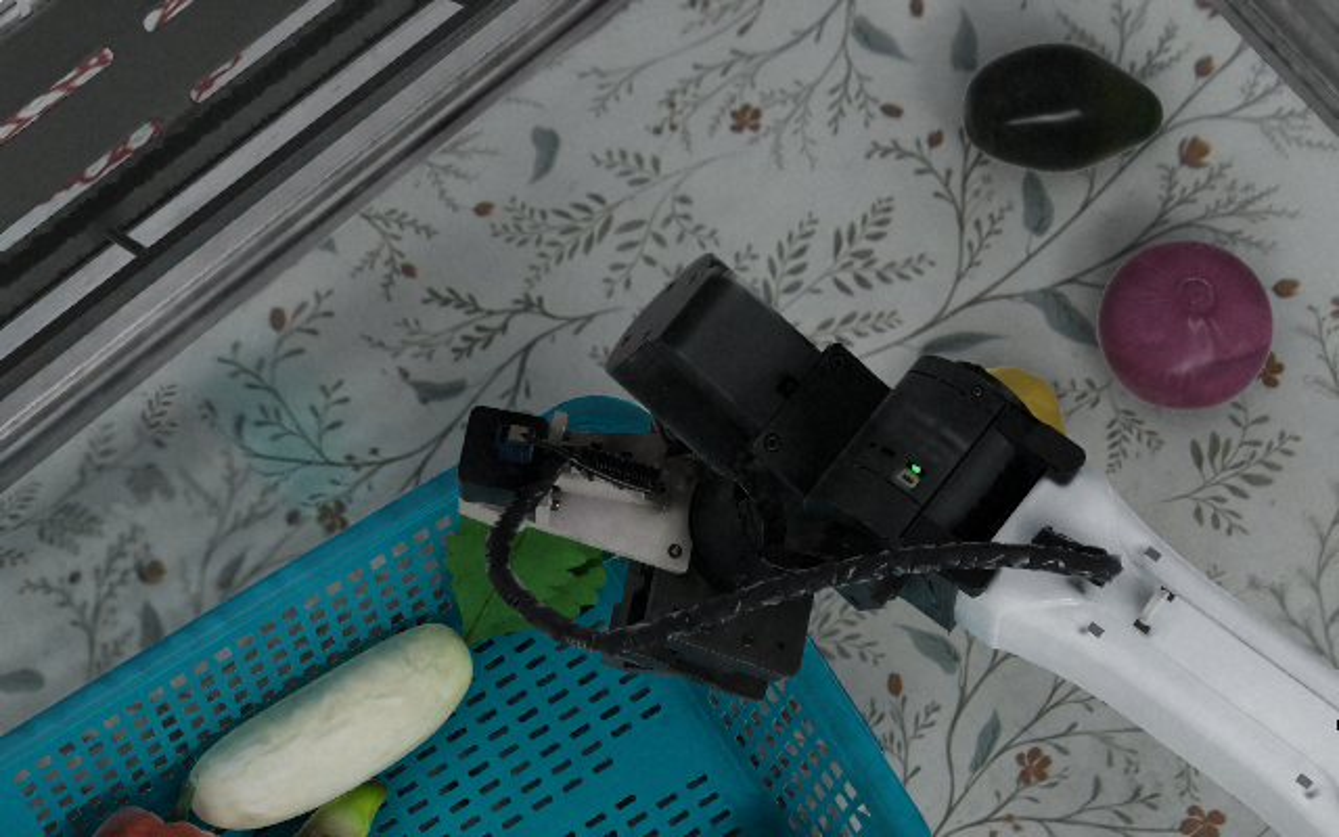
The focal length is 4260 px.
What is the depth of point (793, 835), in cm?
180.7
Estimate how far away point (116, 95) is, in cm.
153.4
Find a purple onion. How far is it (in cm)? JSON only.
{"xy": [1208, 304], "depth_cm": 183.3}
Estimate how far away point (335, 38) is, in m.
1.567
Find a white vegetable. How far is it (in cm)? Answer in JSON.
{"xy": [289, 771], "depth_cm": 177.4}
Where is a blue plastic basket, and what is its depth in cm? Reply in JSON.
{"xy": [681, 737], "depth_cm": 182.8}
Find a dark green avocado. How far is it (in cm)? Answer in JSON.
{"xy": [1019, 122], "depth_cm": 186.8}
